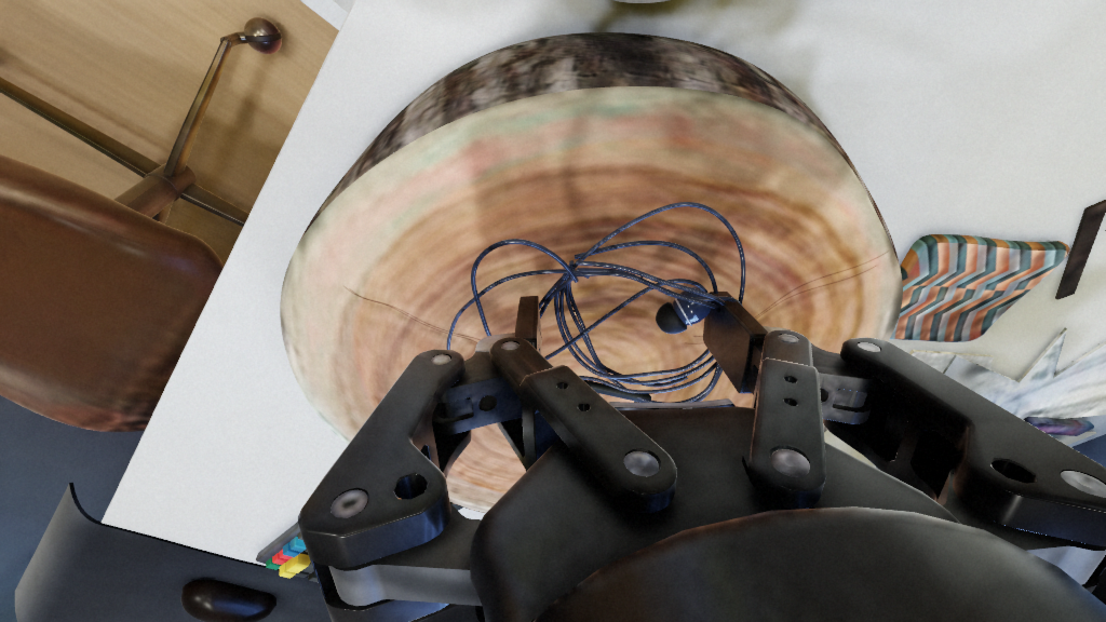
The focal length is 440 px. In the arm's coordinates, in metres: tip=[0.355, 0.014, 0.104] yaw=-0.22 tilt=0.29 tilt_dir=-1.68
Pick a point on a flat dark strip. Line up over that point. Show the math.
Flat dark strip: pixel (1089, 216)
Going straight down, the gripper lands at: (607, 267)
Gap right in the image ≈ 0.322 m
Gap up in the image ≈ -0.025 m (as if seen from straight overhead; perspective puts the point's pixel above the landing spot)
Image right, in the arm's axes = (cos(yaw), sin(yaw)) = (cos(-0.22), sin(-0.22)) = (0.976, -0.218)
Image up, in the arm's axes = (-sin(yaw), cos(yaw)) = (0.218, 0.976)
Move = gap right * image right + gap up * image up = 0.322 * (0.976, -0.218) + (-0.025) * (0.218, 0.976) = (0.309, -0.095) m
New position = tip + move = (0.355, 0.014) + (0.309, -0.095) = (0.664, -0.081) m
Length of the move = sqrt(0.309^2 + (-0.095)^2) = 0.323 m
Lined up before moving (within 0.02 m)? 0.323 >= 0.02, so no
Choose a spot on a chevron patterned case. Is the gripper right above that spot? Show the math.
Chevron patterned case: pixel (979, 285)
Going straight down, the gripper lands at: (607, 267)
Gap right in the image ≈ 0.275 m
Gap up in the image ≈ -0.073 m
Image right, in the arm's axes = (cos(yaw), sin(yaw)) = (cos(-0.22), sin(-0.22)) = (0.976, -0.218)
Image up, in the arm's axes = (-sin(yaw), cos(yaw)) = (0.218, 0.976)
Move = gap right * image right + gap up * image up = 0.275 * (0.976, -0.218) + (-0.073) * (0.218, 0.976) = (0.252, -0.131) m
New position = tip + move = (0.355, 0.014) + (0.252, -0.131) = (0.607, -0.117) m
Length of the move = sqrt(0.252^2 + (-0.131)^2) = 0.284 m
Lined up (within 0.02 m)? 0.284 >= 0.02, so no
